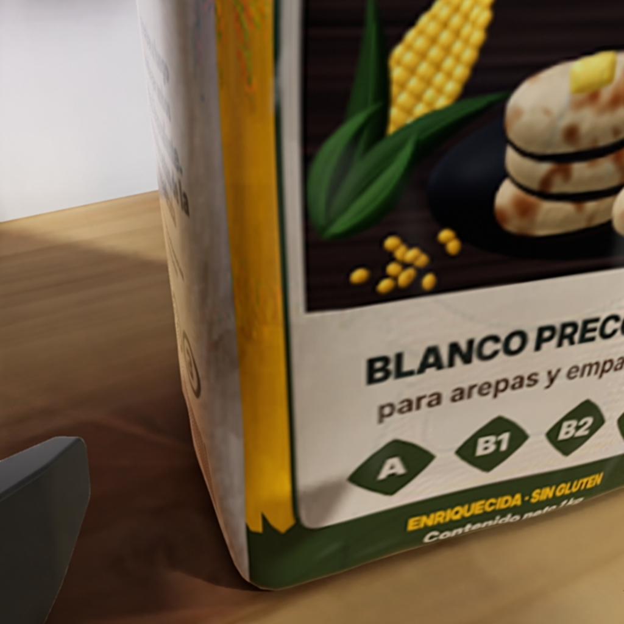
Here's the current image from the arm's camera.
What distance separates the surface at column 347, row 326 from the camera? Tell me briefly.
Estimated at 11.5 cm.
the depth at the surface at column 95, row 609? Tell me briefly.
Maybe 15.2 cm.
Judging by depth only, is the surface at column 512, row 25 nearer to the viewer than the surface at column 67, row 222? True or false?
True.
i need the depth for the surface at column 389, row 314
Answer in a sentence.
I'd say 11.6 cm.
